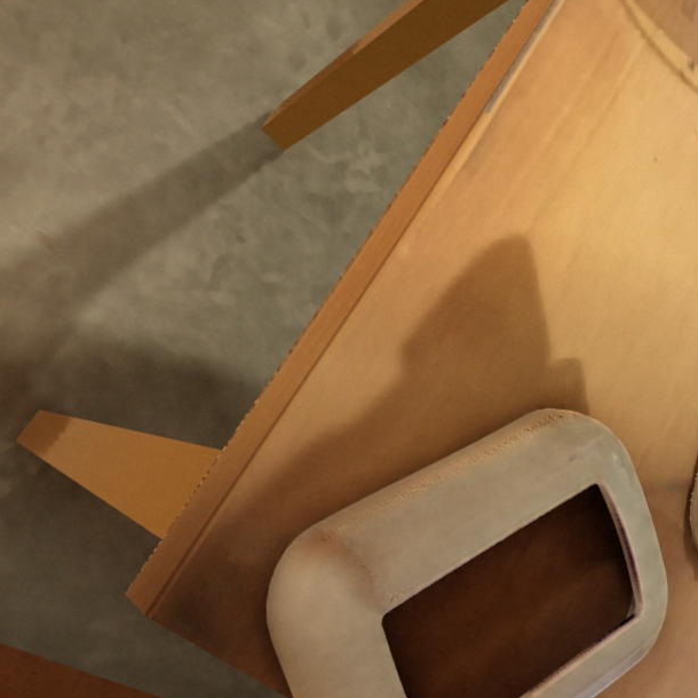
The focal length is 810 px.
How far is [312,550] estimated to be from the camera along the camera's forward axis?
16.6cm

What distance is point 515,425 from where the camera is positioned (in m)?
0.197

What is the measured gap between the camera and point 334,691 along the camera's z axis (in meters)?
0.161

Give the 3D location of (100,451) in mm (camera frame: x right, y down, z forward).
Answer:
(-144, 59, 470)

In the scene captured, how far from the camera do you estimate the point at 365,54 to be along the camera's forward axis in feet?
2.398

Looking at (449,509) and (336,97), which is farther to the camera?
(336,97)

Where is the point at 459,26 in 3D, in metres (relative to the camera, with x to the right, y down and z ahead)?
(0.087, -0.253, 0.639)

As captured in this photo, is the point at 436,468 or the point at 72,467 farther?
the point at 72,467

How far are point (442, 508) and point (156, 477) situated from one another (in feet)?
0.665

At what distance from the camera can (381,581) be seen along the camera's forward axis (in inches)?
6.40

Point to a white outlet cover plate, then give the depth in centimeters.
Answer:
(351, 547), 16.5 centimeters

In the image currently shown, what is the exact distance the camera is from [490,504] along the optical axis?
176 mm

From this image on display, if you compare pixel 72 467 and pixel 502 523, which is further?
pixel 72 467

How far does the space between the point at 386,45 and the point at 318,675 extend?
637mm

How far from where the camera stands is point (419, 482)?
180mm

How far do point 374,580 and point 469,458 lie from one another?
3.9 centimetres

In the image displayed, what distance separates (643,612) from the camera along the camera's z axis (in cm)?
19.3

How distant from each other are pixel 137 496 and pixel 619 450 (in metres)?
0.224
